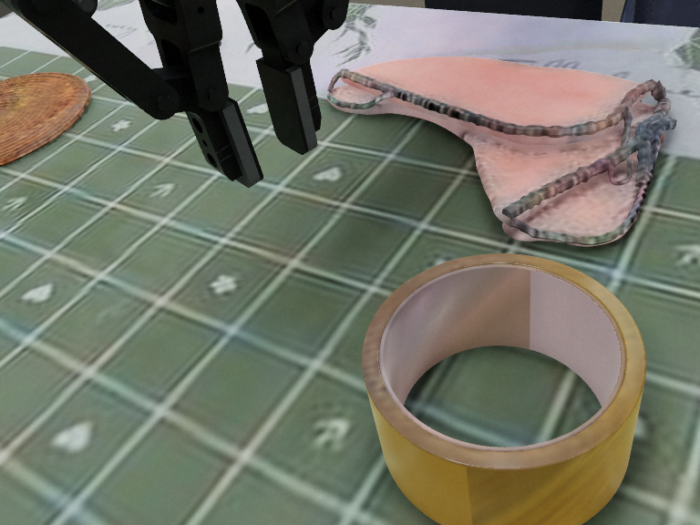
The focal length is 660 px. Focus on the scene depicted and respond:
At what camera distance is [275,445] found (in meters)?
0.260

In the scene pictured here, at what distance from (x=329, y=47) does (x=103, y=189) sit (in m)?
0.212

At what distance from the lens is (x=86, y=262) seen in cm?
37.0

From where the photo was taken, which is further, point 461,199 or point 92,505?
point 461,199

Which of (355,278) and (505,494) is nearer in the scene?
(505,494)

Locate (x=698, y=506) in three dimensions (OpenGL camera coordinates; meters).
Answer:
(0.113, -0.079, -0.215)

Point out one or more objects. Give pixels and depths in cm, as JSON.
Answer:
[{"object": "yellow tape roll", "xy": [524, 288], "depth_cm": 25.0}, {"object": "pink cloth", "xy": [528, 135], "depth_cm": 35.7}]

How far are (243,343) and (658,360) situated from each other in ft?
0.574

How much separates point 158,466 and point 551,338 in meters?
0.163

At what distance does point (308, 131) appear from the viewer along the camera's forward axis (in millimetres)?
268

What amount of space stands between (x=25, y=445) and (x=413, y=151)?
25.4 cm

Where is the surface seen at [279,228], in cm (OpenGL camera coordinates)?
(-3.9, 1.9, -36.3)

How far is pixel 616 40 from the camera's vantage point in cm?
45.2

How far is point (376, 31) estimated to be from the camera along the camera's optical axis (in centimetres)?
53.1

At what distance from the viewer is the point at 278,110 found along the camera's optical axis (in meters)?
0.271

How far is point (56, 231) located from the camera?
398 mm

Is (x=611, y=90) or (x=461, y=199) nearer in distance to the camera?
(x=461, y=199)

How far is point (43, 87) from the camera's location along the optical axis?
0.550 metres
